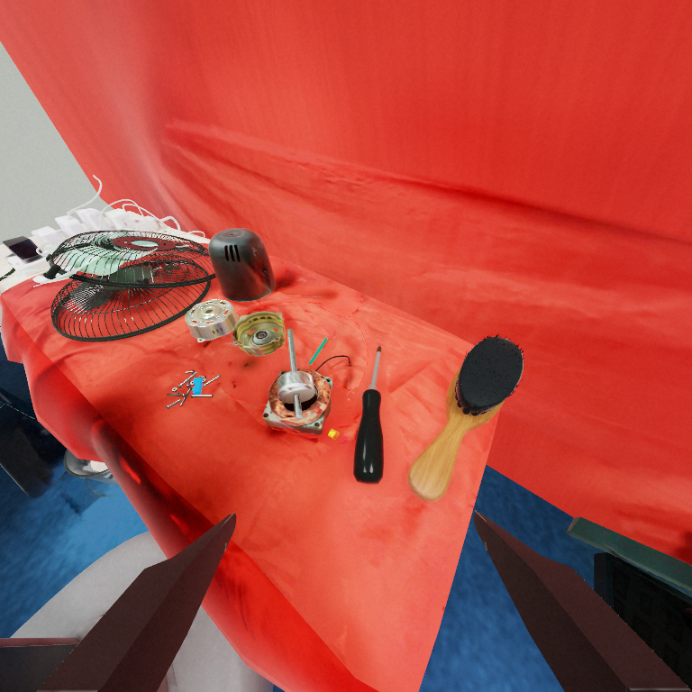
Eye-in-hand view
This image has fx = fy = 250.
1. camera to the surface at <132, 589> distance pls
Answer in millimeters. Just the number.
67
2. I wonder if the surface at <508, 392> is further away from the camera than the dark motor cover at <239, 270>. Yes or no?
No.
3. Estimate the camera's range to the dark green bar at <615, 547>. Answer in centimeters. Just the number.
61.4
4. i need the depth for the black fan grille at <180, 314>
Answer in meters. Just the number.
0.452
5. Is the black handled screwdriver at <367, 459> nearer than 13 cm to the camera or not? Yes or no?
No.
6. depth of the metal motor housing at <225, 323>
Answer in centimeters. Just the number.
41.3
